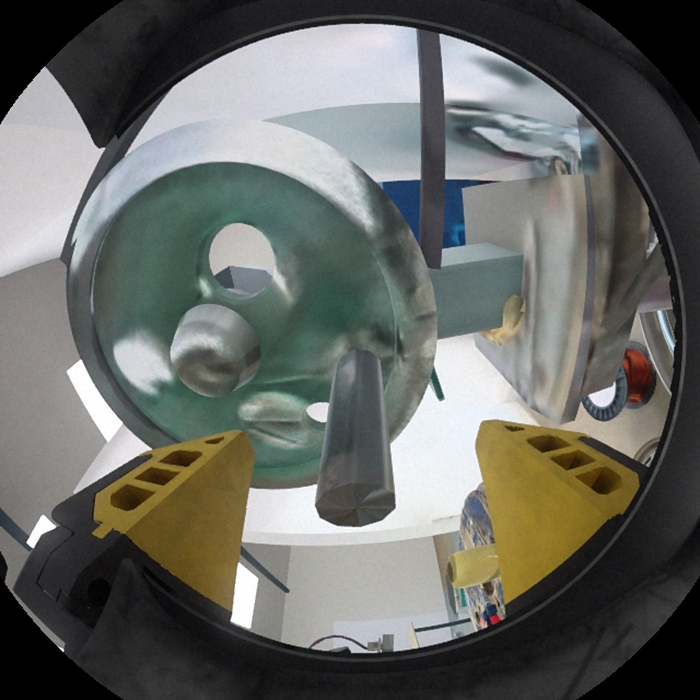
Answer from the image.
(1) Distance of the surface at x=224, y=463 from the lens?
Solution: About 7.7 centimeters.
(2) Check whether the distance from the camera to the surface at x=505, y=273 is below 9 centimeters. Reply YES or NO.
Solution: NO.
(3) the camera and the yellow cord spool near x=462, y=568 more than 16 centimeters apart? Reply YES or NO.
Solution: YES.
